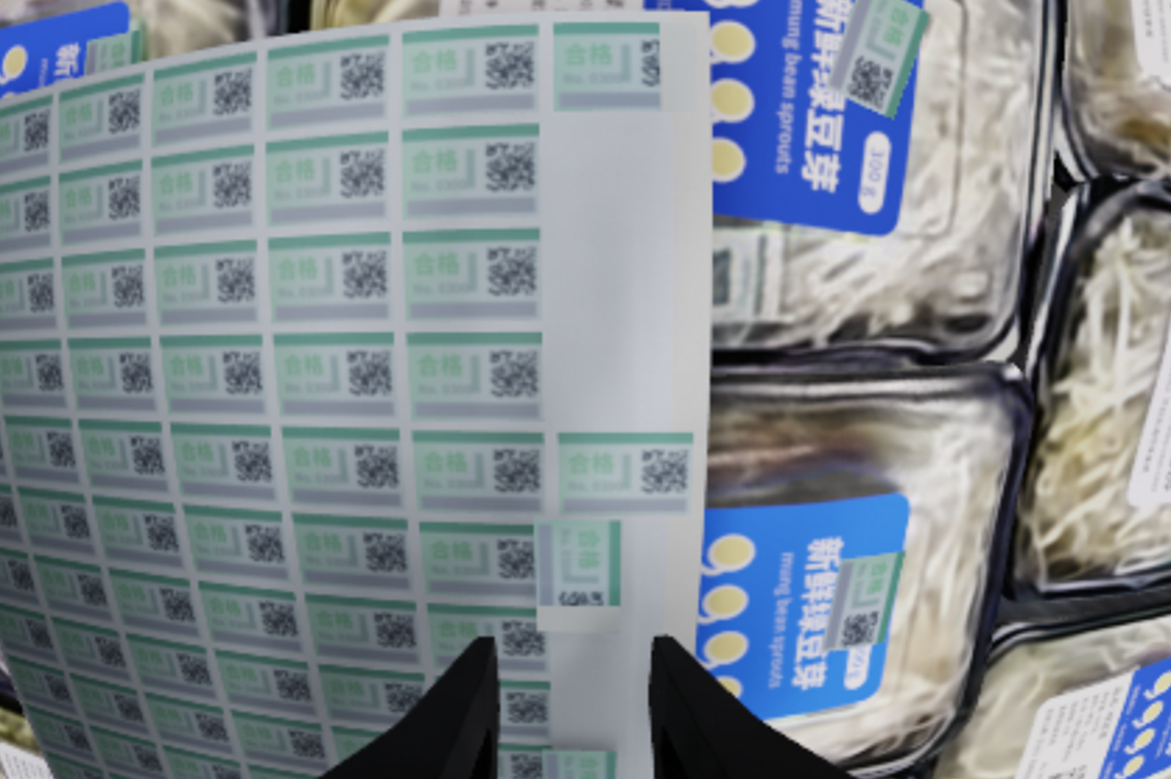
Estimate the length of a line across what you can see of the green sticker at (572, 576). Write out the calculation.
Real span ~ 1.7 cm
Endpoints: (537, 576), (620, 576)
Span in the image = 620 - 537 = 83 px
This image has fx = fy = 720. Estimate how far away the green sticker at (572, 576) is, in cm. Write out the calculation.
Depth = focal length * real span / span in the image = 720 * 1.7 / 83 = 14.7 cm
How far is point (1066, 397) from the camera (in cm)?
15.7
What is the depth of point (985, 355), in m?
0.164
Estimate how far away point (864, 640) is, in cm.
15.4
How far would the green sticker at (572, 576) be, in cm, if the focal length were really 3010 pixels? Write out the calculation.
Depth = focal length * real span / span in the image = 3010 * 1.7 / 83 = 61.7 cm
